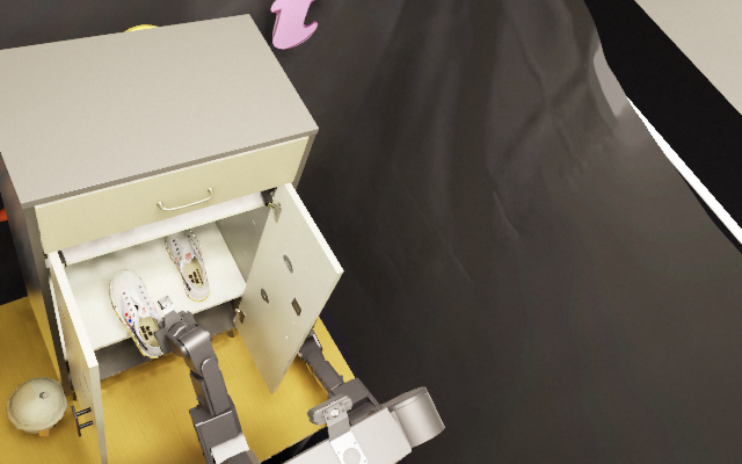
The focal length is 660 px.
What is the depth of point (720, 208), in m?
1.469
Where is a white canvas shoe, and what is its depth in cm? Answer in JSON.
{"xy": [140, 311], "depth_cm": 166.3}
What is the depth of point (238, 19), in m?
1.391
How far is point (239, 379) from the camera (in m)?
2.086
